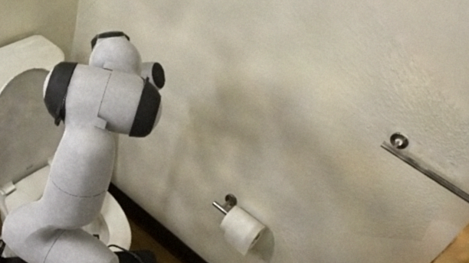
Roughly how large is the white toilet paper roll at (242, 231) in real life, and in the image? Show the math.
Real size: about 15.0 cm
Opposite edges: (224, 217), (255, 242)
Apparent size = sqrt((255 - 224)^2 + (242 - 217)^2) = 40 px
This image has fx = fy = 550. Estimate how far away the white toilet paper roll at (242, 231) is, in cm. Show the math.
Depth = focal length * real size / apparent size = 550 * 15.0 / 40 = 206.2 cm
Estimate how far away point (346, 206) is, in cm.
172.9
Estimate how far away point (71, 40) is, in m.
2.256
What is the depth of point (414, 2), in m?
1.359
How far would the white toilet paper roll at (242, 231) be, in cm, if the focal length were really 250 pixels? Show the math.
Depth = focal length * real size / apparent size = 250 * 15.0 / 40 = 93.8 cm
